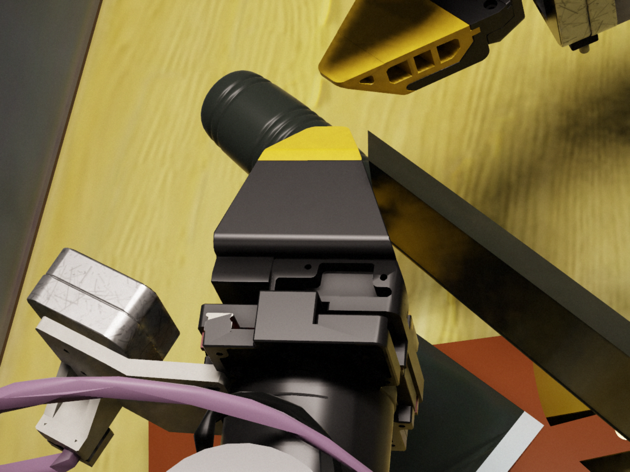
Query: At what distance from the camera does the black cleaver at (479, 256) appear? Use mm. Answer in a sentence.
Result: That's 472 mm.
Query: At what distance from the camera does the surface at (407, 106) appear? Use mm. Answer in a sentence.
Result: That's 889 mm.
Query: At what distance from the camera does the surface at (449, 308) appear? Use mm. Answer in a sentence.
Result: That's 821 mm.
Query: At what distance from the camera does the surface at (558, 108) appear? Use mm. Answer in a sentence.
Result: That's 875 mm.
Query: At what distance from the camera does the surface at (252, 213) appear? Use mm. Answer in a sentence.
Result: That's 497 mm.
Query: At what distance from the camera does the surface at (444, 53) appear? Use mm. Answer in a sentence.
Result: That's 644 mm.
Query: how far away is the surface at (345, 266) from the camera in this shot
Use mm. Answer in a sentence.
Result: Its depth is about 492 mm.
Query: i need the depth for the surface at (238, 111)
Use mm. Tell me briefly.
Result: Around 553 mm.
